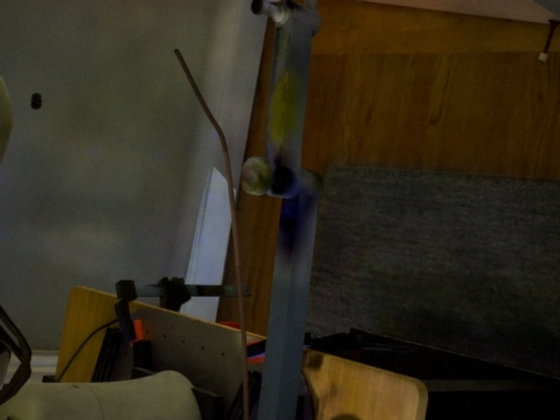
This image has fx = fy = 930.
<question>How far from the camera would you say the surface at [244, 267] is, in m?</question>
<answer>~2.34 m</answer>
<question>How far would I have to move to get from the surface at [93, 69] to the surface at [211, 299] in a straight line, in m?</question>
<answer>~0.67 m</answer>
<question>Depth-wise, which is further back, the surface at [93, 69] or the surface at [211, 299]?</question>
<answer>The surface at [211, 299]</answer>
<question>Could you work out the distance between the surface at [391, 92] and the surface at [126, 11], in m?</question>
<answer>~0.63 m</answer>
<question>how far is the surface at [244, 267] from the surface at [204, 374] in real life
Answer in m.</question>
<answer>~1.13 m</answer>
